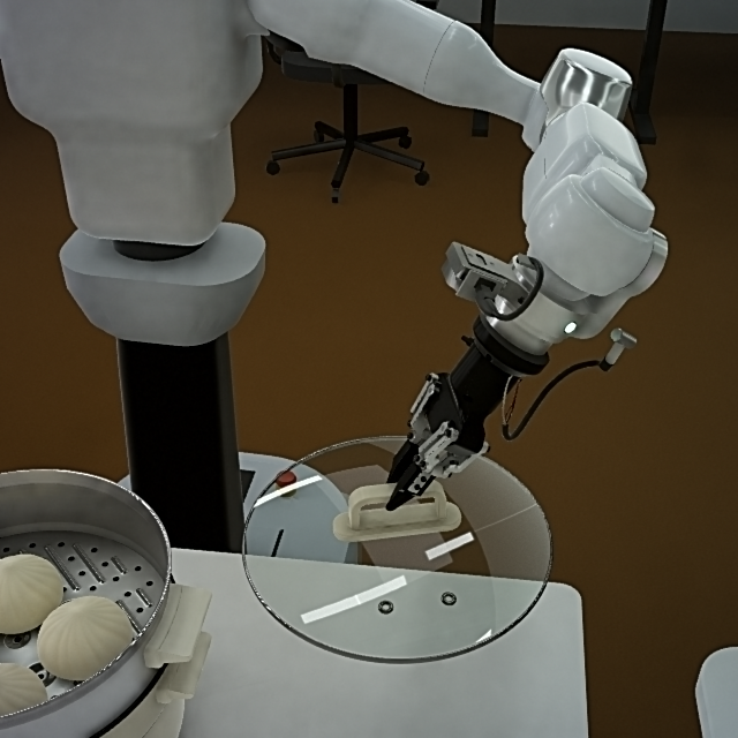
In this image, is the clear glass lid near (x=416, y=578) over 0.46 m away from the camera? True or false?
True
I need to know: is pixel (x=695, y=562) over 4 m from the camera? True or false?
False
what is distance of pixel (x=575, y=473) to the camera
~2.47 m
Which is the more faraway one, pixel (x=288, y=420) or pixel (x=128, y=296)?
Pixel (x=288, y=420)
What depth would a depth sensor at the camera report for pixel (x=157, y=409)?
~1.41 m
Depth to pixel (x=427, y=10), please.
~1.10 m
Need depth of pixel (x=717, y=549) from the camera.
~2.25 m
